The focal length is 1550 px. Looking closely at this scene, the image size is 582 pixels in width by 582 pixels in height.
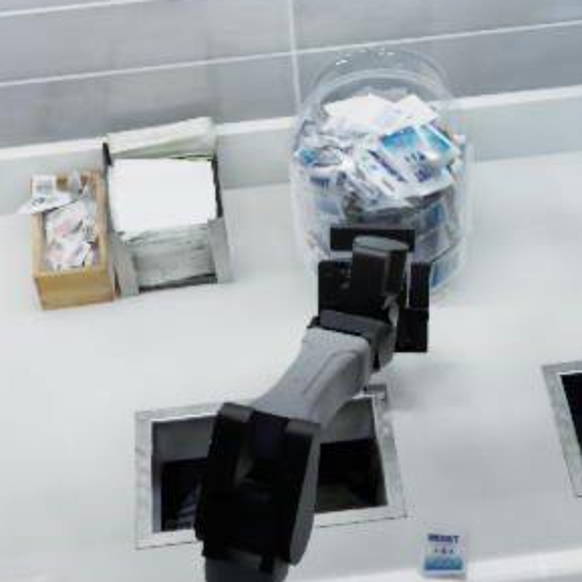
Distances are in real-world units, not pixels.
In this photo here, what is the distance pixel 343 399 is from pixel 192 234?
0.446 metres

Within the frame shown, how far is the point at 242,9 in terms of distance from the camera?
6.014 ft

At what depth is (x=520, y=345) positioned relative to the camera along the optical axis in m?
1.803

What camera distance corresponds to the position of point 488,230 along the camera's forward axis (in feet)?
6.351

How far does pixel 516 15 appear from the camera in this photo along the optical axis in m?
1.871

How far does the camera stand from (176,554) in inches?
64.64

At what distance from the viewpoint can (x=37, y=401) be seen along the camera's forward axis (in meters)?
1.802

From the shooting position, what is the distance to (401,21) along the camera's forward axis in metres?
1.864

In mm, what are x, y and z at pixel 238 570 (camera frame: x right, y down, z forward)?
(-45, 241, 1336)

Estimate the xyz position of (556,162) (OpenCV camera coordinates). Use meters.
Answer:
(0.348, -0.169, 2.012)

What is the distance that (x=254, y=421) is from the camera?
135.4 cm

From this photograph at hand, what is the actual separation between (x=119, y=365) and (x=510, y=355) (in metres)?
0.459
